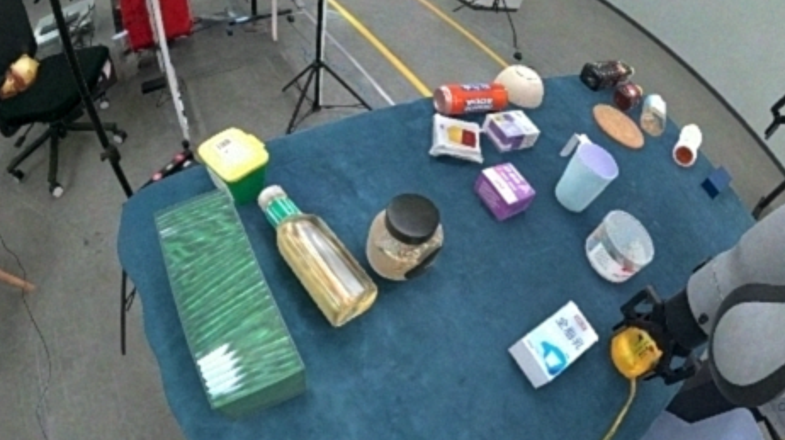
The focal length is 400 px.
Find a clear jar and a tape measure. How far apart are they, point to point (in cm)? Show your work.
Clear jar: pixel (389, 265), depth ~ 47.4 cm
Tape measure: pixel (629, 359), depth ~ 46.5 cm
Difference across the image ~ 35.2 cm
Depth difference = 47.4 - 46.5 = 0.9 cm
Total distance = sqrt(difference across the image**2 + depth difference**2) = sqrt(35.2**2 + 0.9**2) = 35.2 cm
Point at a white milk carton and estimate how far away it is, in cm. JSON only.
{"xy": [564, 337], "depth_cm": 47.0}
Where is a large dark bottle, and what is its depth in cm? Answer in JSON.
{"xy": [612, 68], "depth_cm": 88.1}
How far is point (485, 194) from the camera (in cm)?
60.3
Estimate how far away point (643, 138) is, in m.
0.817
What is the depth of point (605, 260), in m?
0.557
